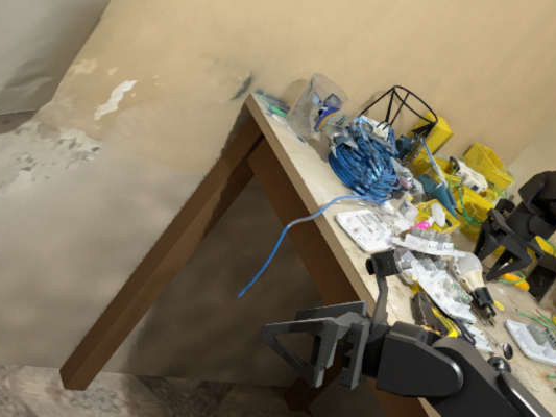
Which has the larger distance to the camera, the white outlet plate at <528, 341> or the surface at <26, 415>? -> The surface at <26, 415>
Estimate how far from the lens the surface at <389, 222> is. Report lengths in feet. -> 4.8 feet
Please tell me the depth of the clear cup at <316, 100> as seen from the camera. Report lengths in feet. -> 4.9 feet
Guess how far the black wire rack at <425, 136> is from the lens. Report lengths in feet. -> 5.4 feet
